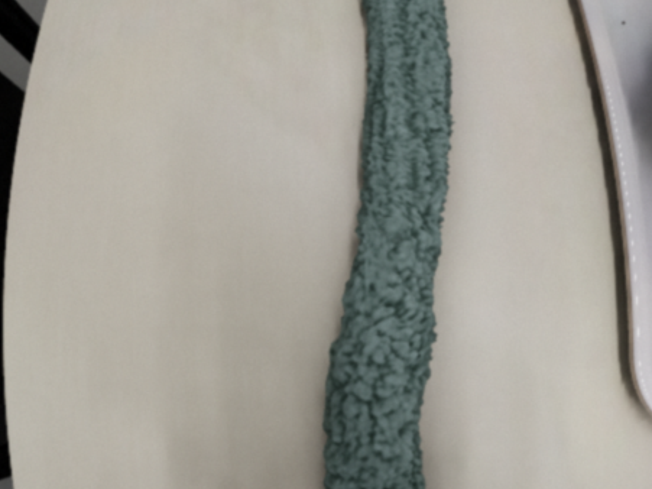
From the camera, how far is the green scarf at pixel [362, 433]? ~145 millimetres
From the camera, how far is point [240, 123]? ~202 millimetres
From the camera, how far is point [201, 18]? ~216 millimetres
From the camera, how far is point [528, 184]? ~190 millimetres
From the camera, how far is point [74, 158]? ~204 millimetres
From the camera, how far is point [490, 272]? ~183 millimetres
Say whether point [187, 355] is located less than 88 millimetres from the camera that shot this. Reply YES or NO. NO
